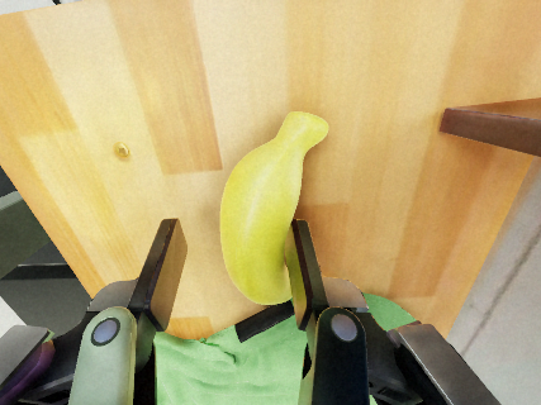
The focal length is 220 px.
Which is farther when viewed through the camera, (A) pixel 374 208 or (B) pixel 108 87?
(A) pixel 374 208

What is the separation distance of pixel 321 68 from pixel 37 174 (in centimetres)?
13.8

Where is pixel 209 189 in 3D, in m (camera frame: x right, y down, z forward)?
(-0.031, -0.006, 0.106)

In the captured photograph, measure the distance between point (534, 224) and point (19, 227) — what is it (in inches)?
21.59

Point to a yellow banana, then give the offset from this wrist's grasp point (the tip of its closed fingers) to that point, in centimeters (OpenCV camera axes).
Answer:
(264, 196), offset (1.4, -1.5, -2.5)

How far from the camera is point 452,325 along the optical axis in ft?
0.549

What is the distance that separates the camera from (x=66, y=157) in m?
0.094

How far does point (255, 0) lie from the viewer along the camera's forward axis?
7.4 centimetres

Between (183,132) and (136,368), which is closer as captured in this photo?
(136,368)

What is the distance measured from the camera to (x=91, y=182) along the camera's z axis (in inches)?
3.98

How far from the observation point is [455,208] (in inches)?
4.70

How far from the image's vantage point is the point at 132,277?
5.22 inches

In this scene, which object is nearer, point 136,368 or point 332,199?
point 136,368

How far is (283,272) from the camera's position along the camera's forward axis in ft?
0.321

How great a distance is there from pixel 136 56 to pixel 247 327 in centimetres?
16.1

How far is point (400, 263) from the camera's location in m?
0.136

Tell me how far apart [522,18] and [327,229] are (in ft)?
0.335

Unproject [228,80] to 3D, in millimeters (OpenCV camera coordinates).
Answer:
(-17, -48, 85)
